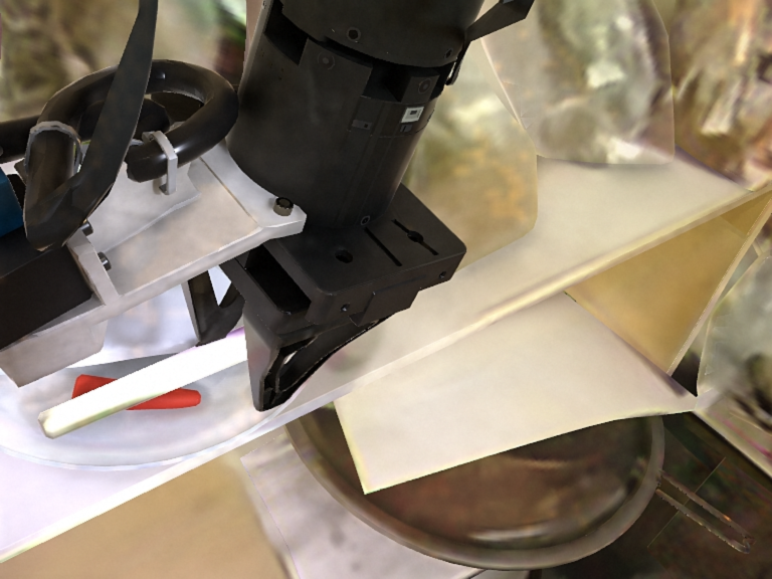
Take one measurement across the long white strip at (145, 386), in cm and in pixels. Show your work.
Actual size: about 1.5 cm
Edge pixels: (138, 370), (151, 398)
Apparent size = sqrt((151 - 138)^2 + (398 - 370)^2) = 31 px
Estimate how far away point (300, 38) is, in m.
0.219
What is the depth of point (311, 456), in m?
0.721
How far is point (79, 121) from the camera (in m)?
0.198
